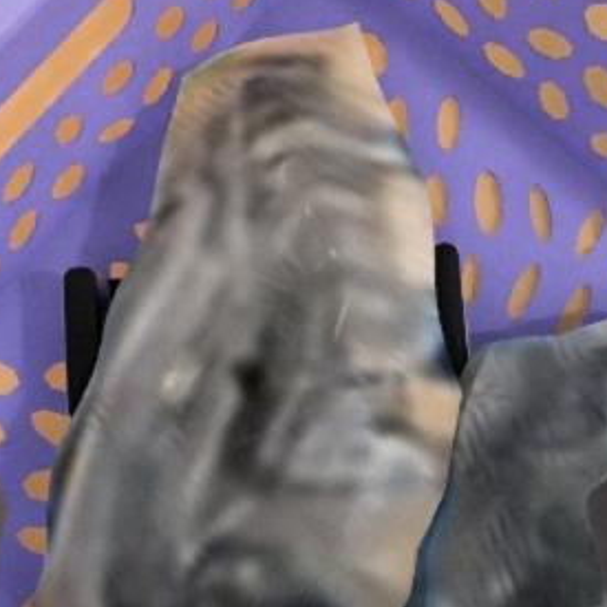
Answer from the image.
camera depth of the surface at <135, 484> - 18 cm.
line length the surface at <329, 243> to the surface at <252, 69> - 4 cm.
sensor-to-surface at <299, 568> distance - 17 cm.
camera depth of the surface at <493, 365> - 19 cm.
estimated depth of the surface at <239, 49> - 20 cm.
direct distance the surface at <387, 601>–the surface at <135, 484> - 5 cm.
